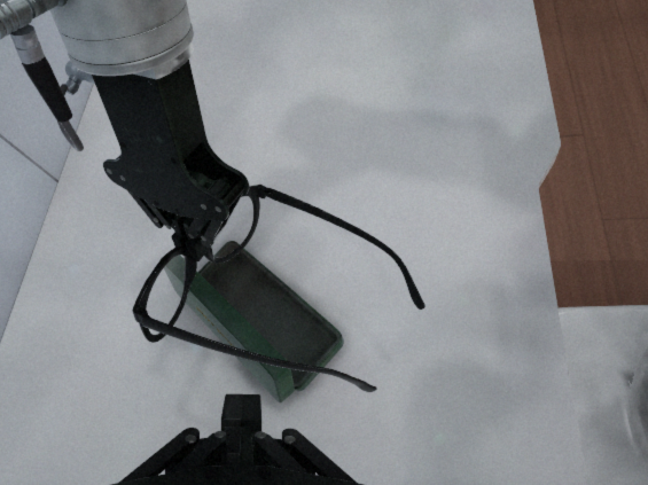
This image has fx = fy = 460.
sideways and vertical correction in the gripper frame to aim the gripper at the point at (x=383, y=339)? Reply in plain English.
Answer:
The sideways and vertical offset from the gripper's axis to the point at (x=383, y=339) is 11.7 centimeters to the right and 6.3 centimeters down.
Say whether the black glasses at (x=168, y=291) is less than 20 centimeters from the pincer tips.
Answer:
yes
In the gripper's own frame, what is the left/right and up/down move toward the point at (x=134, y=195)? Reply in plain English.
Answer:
Move 7.2 centimeters to the left and 7.6 centimeters up to align with the point at (x=134, y=195).
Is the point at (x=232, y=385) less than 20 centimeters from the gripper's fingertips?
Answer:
no
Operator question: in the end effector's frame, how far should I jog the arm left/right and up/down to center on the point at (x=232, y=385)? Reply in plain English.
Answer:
The alignment correction needed for the point at (x=232, y=385) in the end effector's frame is 1.9 centimeters to the left and 11.6 centimeters down.
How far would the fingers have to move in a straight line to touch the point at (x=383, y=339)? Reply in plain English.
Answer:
Around 24.9 centimeters to the point at (x=383, y=339).
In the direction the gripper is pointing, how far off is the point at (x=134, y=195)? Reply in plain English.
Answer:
About 12.1 centimeters.
